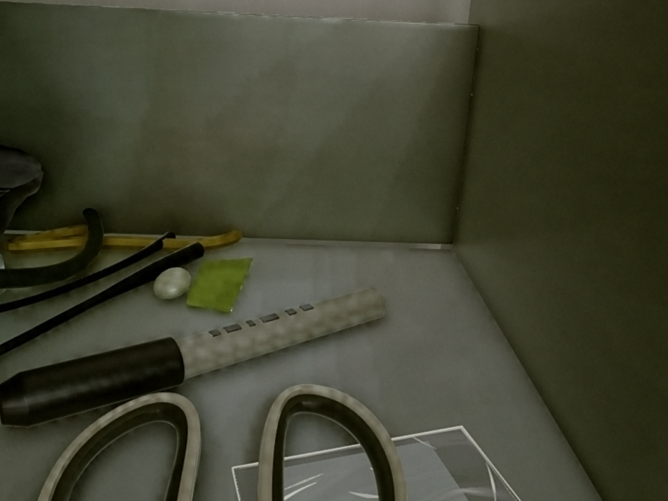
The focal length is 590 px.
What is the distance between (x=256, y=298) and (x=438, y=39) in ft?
0.448

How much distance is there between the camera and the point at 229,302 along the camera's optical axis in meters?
0.225

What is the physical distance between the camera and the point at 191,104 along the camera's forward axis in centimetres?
26.2

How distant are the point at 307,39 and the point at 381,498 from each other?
19.1 centimetres

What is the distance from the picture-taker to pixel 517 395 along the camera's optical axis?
187 mm

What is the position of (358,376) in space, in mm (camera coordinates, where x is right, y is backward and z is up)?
(8, -192, -40)

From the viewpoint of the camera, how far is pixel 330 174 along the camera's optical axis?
278 mm

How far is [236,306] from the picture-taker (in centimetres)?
23.0

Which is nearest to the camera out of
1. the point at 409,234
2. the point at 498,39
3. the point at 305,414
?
the point at 305,414

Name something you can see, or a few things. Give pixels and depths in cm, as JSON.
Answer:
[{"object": "black cable", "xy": [50, 276], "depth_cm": 21.4}, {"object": "scissors", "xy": [176, 496], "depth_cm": 12.8}, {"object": "green flat square", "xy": [227, 281], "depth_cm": 24.1}, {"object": "yellow rubber band", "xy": [29, 242], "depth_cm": 26.0}, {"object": "marker pen", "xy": [366, 308], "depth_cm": 21.7}]

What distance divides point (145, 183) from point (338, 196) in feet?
0.301

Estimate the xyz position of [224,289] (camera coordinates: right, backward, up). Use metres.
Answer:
(-0.044, -0.236, -0.015)

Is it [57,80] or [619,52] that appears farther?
[57,80]

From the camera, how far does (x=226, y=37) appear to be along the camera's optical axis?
9.90 inches

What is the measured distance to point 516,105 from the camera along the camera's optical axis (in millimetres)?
211

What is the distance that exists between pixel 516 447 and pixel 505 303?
0.066 m

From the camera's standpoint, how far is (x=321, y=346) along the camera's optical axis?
0.678 feet

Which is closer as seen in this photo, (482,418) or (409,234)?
(482,418)
